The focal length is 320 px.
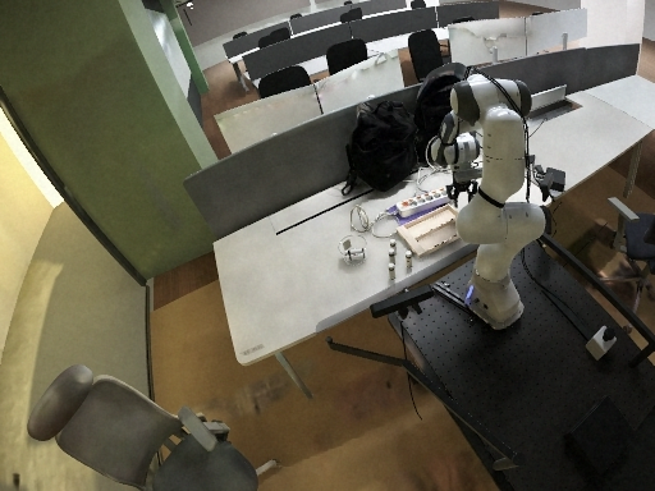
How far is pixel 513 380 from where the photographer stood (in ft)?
2.67

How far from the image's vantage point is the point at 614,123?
62.74 inches

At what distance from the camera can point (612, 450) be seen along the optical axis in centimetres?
50.5

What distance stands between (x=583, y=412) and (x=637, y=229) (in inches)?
57.06

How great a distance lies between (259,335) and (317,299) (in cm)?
27.3

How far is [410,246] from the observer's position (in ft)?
4.26

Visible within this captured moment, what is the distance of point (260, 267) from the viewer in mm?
1447

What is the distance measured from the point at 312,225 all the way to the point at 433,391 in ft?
3.35

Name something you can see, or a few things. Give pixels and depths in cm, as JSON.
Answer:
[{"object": "clear plastic container", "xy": [353, 243], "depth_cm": 137.1}, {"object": "office chair", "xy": [636, 238], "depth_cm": 128.7}, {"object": "black backpack", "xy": [383, 161], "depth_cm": 148.0}, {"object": "white power strip", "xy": [429, 197], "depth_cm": 145.3}, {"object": "wooden tray", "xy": [427, 226], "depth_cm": 136.5}, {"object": "grey chair", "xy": [82, 417], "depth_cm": 85.8}]

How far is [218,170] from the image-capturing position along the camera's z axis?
4.703 feet

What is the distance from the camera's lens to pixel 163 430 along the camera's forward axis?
3.611 feet

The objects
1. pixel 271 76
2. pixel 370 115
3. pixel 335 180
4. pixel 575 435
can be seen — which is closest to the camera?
pixel 575 435

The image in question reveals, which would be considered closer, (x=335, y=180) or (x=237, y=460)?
(x=237, y=460)

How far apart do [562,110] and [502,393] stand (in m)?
2.42

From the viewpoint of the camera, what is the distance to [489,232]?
2.415 ft

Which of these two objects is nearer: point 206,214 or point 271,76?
point 206,214

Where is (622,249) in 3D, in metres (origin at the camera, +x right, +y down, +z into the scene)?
(1.714, 0.026, 1.304)

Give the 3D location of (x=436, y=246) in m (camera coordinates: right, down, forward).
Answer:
(0.445, 0.003, 1.252)
